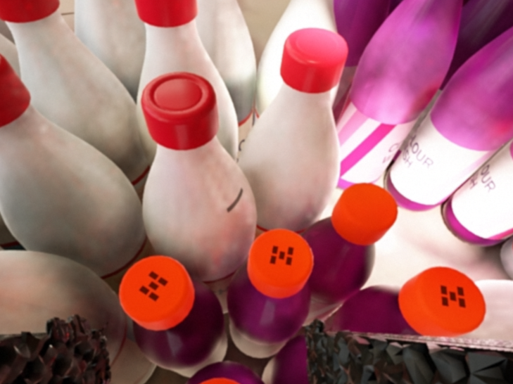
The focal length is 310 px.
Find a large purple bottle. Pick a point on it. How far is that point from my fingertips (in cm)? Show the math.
Where the fingertips would meet: pixel (205, 358), depth: about 7.3 cm
Large purple bottle: pixel (414, 56), depth: about 22.2 cm
Ahead = object depth - fingertip depth = 22.2 - 7.3 = 14.9 cm
Right of the fingertips: about 13.0 cm
Down from the fingertips: about -15.6 cm
Straight-line distance = sqrt(ahead^2 + right^2 + down^2) = sqrt(14.9^2 + 13.0^2 + (-15.6)^2) = 25.2 cm
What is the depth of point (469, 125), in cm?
24.5
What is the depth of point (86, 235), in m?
0.16
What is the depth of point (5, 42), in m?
0.19
